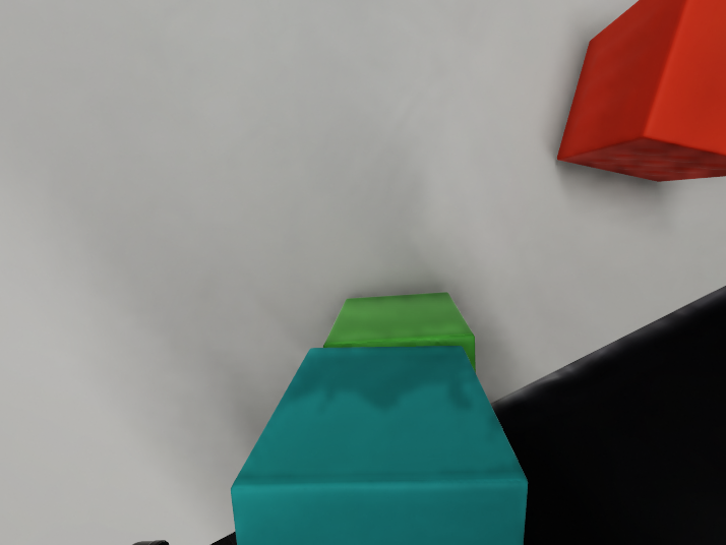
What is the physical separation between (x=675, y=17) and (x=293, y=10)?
5.66 inches

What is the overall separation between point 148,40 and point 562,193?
0.678 ft

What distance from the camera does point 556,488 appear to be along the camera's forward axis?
158 millimetres

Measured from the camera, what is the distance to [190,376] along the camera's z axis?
0.18m

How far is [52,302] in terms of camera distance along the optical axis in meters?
0.18

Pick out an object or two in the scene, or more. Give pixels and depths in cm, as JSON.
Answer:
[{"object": "green cube", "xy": [370, 322], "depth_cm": 12.7}, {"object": "red cube", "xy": [646, 98], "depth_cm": 8.4}]

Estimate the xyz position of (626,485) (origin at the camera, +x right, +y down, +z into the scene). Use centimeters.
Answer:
(13.2, 10.3, 14.0)

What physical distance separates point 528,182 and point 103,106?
0.673 feet

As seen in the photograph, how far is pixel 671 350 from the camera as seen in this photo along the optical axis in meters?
0.18

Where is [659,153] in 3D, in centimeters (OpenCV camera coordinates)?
(10.7, -4.3, 9.3)

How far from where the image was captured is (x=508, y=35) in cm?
12.6

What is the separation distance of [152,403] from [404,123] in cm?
20.2

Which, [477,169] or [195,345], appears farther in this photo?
[195,345]

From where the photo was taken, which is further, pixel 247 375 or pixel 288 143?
pixel 247 375

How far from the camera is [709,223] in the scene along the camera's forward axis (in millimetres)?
133

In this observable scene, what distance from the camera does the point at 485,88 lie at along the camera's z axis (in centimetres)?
13.3

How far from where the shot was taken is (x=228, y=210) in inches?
6.34
